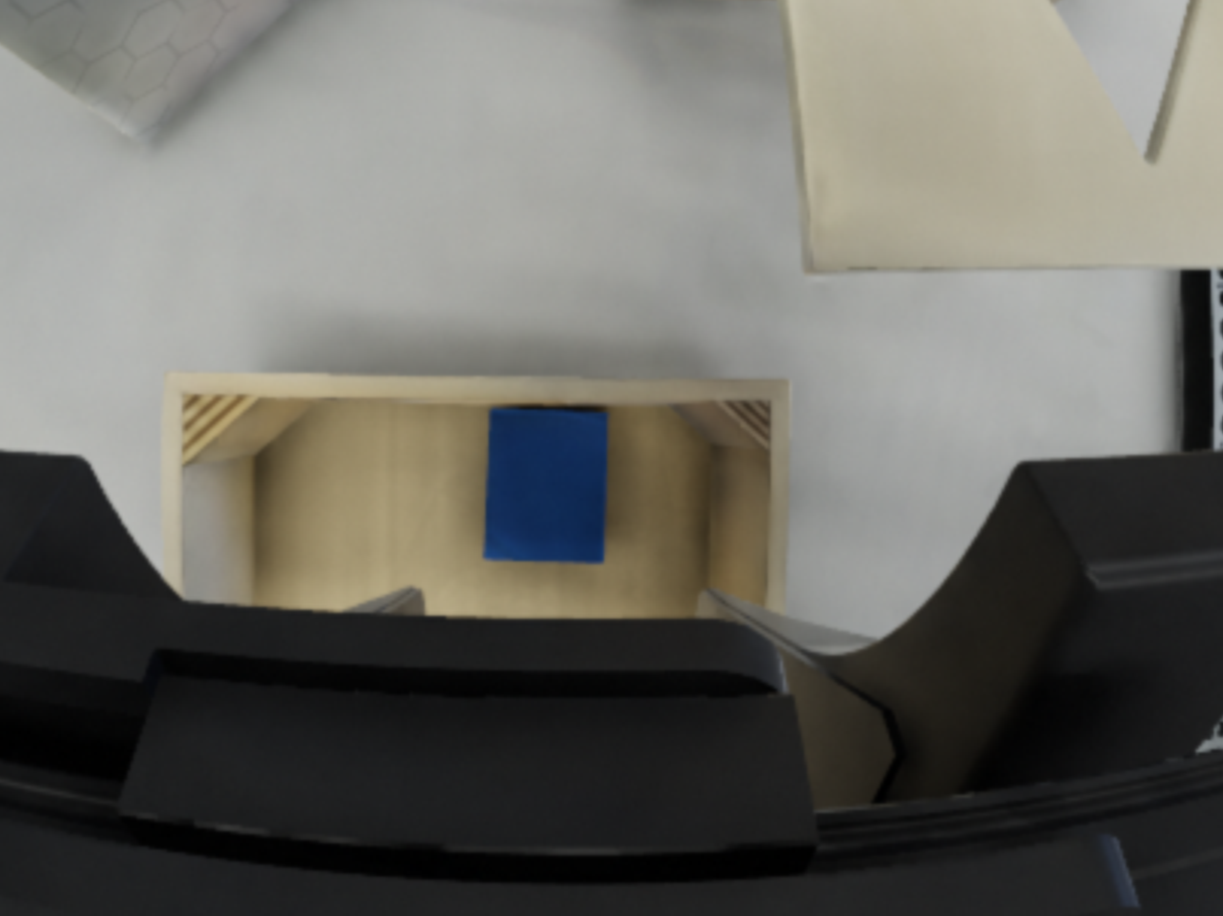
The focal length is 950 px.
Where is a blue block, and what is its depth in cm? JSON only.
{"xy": [556, 486], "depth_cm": 23.1}
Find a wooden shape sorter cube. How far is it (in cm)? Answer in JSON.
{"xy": [890, 56], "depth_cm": 13.0}
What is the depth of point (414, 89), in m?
0.26
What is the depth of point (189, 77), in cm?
24.1
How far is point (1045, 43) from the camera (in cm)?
13.2
